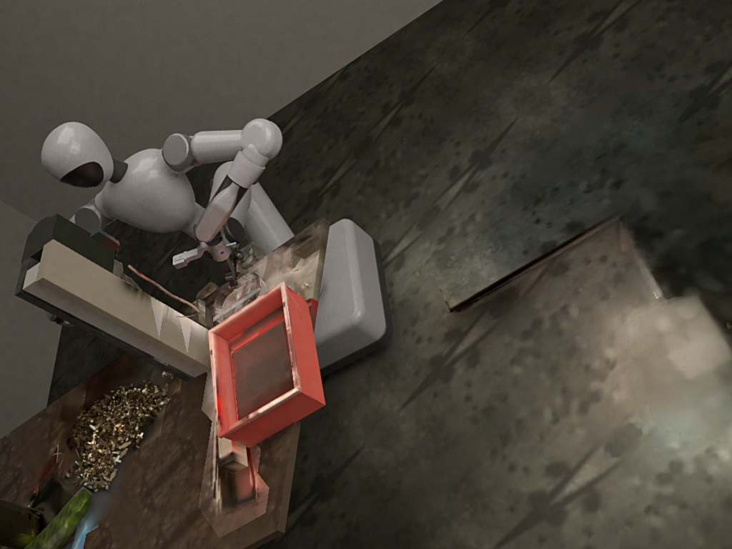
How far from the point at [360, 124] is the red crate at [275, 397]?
About 7.3 ft
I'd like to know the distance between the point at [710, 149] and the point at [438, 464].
About 4.9 ft
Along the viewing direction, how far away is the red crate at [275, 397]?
About 7.4 ft
